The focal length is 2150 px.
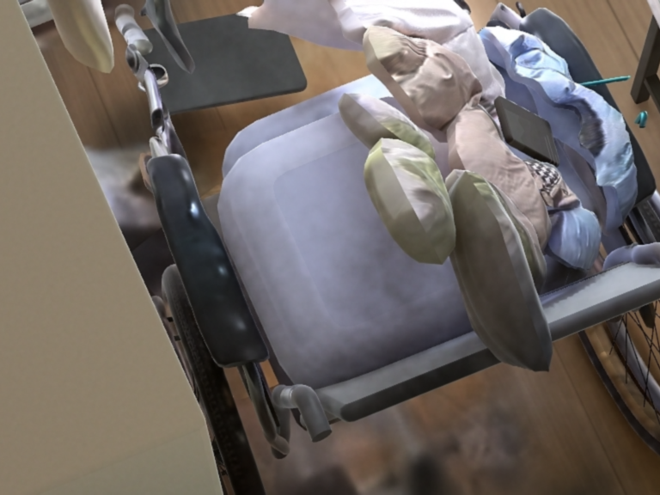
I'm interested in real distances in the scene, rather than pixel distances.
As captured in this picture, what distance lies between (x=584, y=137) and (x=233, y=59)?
758mm

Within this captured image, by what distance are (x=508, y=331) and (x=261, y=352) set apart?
1.373ft

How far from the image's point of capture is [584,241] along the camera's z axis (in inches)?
91.44

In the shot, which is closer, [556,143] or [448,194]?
[448,194]

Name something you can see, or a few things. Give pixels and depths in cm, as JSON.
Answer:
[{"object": "blue jacket", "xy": [589, 113], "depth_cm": 240.5}, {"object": "phone", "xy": [524, 134], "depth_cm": 235.1}, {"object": "beige puffy jacket", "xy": [416, 70], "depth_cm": 225.4}]

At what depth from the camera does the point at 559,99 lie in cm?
241.3

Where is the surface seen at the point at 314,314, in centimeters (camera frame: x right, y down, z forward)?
(-1.7, 7.2, 229.9)

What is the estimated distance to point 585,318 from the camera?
2161 mm

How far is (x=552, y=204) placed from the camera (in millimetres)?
2306

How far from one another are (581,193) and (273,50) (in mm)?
708

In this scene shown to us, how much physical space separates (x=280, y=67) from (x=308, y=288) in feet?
2.475

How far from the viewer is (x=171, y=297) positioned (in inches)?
102.09

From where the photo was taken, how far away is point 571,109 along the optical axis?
241.2 centimetres

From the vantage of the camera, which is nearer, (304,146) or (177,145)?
(304,146)

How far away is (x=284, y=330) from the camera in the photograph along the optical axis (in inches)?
91.01

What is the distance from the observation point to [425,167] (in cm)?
211.3

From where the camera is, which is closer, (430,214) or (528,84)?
(430,214)

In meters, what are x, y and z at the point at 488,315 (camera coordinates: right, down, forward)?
(0.152, 0.065, 2.058)
